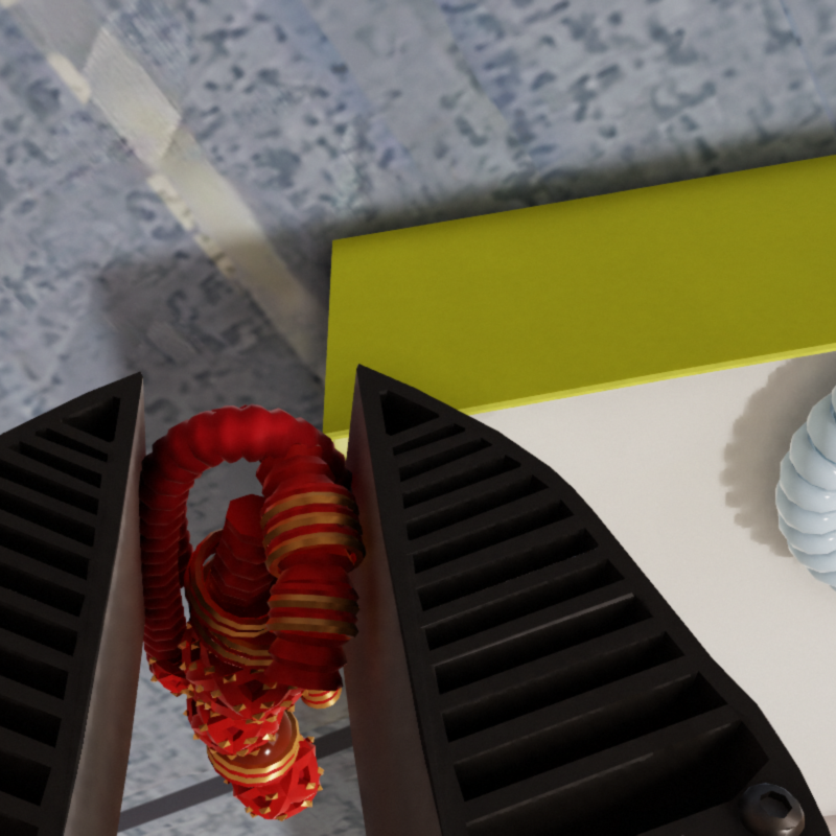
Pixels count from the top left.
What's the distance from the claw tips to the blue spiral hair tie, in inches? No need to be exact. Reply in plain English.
The gap from the gripper tips to the blue spiral hair tie is around 4 inches.

